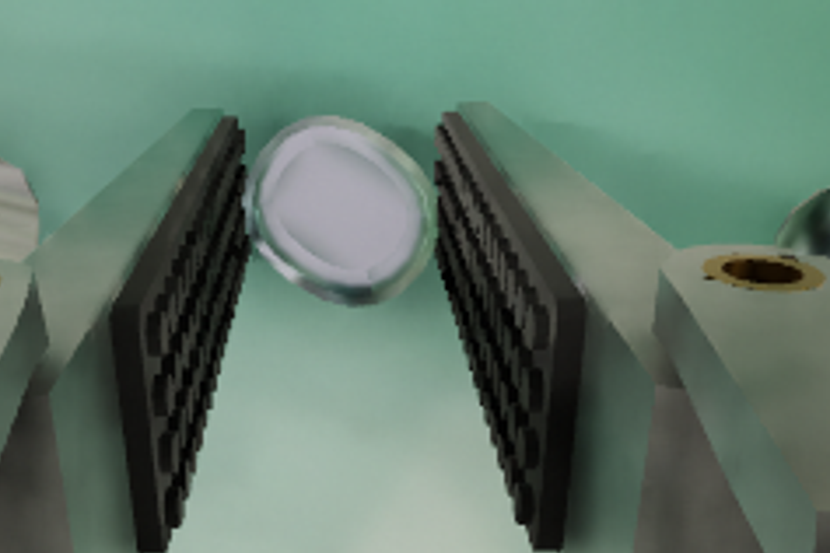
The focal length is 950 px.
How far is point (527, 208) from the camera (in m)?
0.082
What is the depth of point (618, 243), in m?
0.071
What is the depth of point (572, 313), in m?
0.062
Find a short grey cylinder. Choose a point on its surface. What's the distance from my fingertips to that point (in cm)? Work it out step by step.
Where the fingertips would meet: pixel (340, 188), depth ≈ 13.1 cm
Short grey cylinder: pixel (365, 190), depth ≈ 13.8 cm
Ahead = object depth - fingertip depth = 13.8 - 13.1 = 0.7 cm
Right of the fingertips ≈ 0.4 cm
Down from the fingertips ≈ -0.1 cm
Total distance = √(ahead² + right² + down²) = √(0.7² + 0.4² + (-0.1)²) = 0.8 cm
